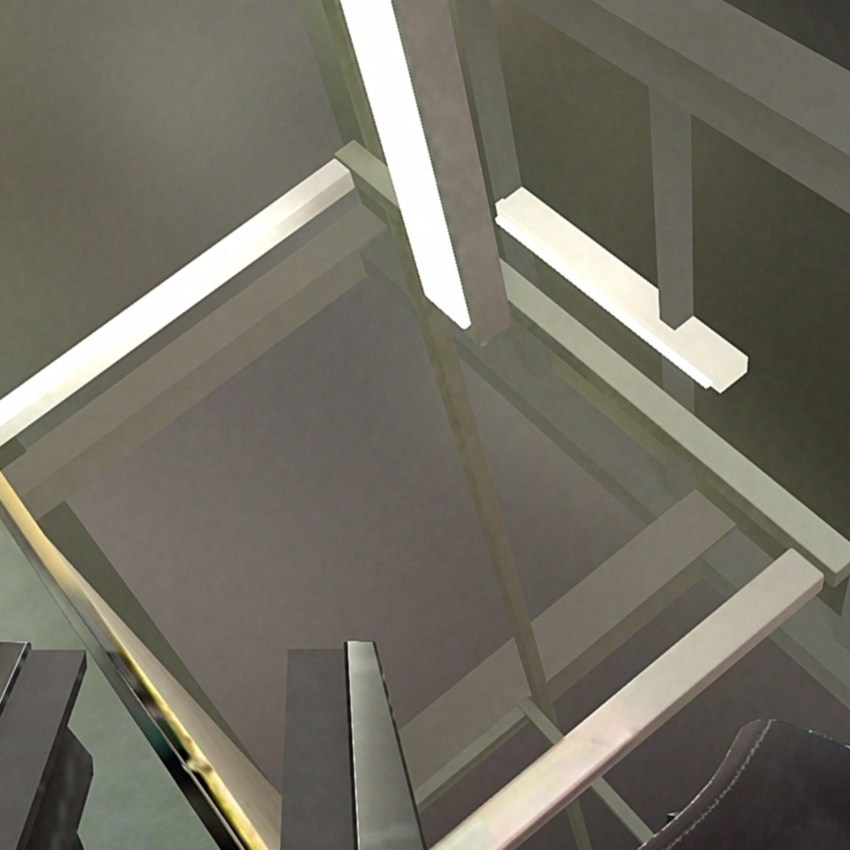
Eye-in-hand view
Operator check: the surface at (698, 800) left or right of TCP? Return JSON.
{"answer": "right"}

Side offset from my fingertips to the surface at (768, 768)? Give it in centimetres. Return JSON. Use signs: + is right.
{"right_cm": 11.1}

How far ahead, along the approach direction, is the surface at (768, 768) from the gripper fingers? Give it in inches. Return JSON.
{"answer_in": 3.0}

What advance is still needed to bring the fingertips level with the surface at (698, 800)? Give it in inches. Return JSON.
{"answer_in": 3.5}

